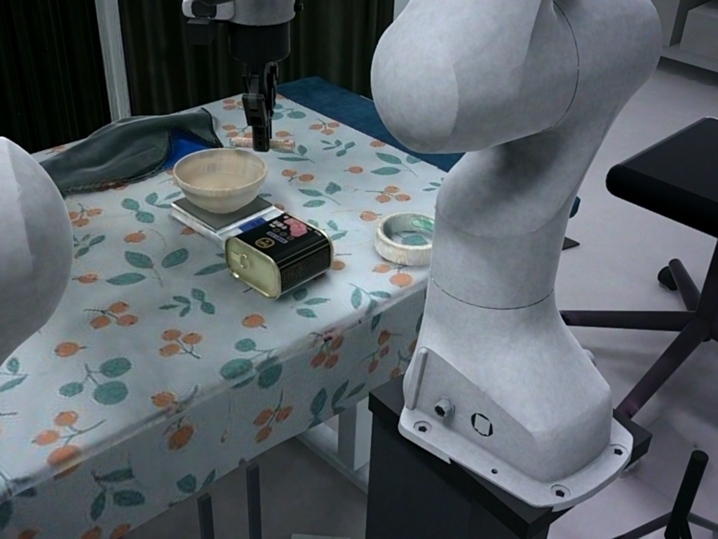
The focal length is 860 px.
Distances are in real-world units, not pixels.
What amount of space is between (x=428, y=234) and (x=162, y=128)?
1.501 feet

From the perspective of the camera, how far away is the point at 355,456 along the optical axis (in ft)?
5.48

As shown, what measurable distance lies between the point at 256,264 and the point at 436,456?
0.33 m

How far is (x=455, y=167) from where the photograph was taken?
2.387 feet

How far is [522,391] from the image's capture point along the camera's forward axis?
2.346ft

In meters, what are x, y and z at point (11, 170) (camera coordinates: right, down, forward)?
(-0.154, -0.044, 0.381)

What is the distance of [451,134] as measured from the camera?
0.58 m

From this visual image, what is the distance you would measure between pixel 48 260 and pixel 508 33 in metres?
0.34

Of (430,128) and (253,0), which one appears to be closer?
(430,128)

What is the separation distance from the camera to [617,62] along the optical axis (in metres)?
0.64

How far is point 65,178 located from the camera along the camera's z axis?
1181 mm

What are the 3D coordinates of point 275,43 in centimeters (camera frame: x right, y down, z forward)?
(-10.0, -27.1, 103.0)

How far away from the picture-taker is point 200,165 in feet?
3.75

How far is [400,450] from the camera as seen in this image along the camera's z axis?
843 mm

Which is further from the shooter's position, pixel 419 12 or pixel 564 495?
pixel 564 495

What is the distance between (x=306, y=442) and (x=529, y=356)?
112.3cm

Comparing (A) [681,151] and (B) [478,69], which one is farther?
(A) [681,151]

